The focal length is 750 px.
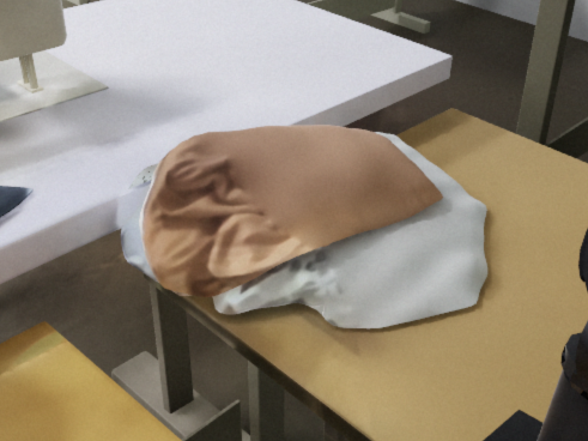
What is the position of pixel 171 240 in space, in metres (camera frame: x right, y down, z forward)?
(-0.115, 0.018, 0.740)

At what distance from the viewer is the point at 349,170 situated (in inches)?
31.62

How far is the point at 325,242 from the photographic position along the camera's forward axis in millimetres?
783

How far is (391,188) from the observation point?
2.712ft

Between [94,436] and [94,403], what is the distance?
37 mm

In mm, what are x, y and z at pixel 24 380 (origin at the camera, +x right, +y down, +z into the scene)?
(-238, 142, 708)

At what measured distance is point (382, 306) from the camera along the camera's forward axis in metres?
0.755

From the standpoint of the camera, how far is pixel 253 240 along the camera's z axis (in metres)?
0.743

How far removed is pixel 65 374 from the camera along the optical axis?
71.4 centimetres

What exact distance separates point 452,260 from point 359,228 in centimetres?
10.5

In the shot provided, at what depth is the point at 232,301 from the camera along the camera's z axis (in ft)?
2.487

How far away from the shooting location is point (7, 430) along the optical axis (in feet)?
2.171

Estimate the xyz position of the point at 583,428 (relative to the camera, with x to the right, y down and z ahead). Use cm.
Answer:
(12.7, 9.1, 32.1)

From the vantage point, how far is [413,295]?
29.99 inches

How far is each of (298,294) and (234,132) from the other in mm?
192
